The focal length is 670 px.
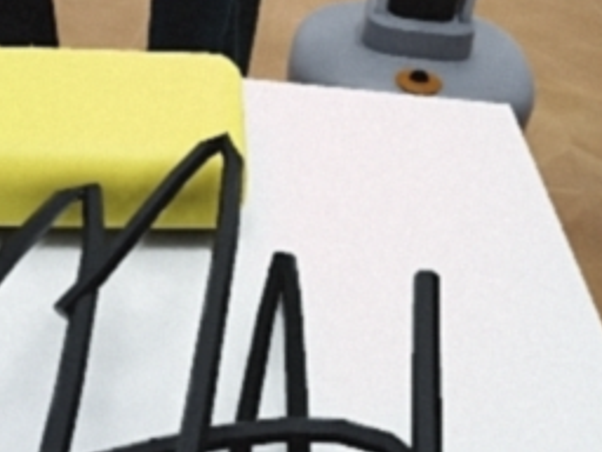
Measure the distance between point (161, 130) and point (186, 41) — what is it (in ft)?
1.242

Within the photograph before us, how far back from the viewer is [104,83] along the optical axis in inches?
8.05

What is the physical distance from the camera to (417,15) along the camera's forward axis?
1409mm

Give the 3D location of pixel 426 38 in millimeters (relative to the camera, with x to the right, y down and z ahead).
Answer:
(264, -396, 1393)

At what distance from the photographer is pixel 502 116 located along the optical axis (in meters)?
0.270

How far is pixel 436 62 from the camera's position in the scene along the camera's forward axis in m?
1.419

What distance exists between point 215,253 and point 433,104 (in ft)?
0.526

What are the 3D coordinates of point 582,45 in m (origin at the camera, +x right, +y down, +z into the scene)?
(0.930, -0.601, 2.219)

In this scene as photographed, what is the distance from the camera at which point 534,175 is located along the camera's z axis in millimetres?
239

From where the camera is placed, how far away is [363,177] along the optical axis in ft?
0.750

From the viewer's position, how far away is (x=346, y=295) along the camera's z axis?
0.186m

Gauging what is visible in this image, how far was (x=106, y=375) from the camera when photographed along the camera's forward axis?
158mm

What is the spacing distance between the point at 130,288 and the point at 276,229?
4.8 centimetres

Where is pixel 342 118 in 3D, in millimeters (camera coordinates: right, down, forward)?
(16, -42, 257)

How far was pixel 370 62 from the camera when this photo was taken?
1.410m
